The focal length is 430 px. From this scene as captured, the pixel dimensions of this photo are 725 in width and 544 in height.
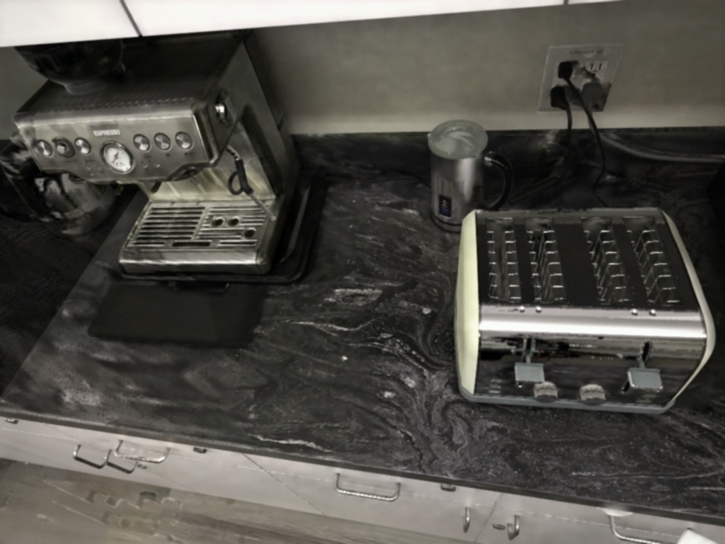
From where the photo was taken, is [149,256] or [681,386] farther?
[149,256]

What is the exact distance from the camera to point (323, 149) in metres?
0.918

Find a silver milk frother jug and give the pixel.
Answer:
(450, 190)

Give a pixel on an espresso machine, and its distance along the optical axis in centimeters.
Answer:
(179, 87), 61.0 centimeters

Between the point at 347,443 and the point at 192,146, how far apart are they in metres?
0.470

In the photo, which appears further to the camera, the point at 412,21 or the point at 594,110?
the point at 594,110

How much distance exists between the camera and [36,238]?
0.998 meters

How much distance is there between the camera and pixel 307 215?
2.891 ft

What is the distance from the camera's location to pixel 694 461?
54.9cm

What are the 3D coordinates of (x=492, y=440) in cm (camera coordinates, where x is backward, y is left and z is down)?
(-59.8, -17.9, 23.2)

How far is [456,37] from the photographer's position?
70.7cm

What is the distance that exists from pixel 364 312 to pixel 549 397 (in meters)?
0.318

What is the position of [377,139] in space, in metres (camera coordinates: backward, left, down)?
(-0.875, -0.029, -0.267)

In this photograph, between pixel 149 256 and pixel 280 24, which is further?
pixel 149 256

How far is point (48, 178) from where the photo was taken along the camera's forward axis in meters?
0.884

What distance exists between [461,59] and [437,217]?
0.895ft

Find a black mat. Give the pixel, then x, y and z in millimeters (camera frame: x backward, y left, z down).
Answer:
[136,322], at (-805, 419, 94)

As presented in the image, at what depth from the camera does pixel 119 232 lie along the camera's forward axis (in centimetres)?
96.9

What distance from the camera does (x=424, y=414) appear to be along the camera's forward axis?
2.075 feet

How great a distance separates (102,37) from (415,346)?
1.868ft

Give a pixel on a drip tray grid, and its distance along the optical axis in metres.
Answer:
[260, 232], 0.803 metres
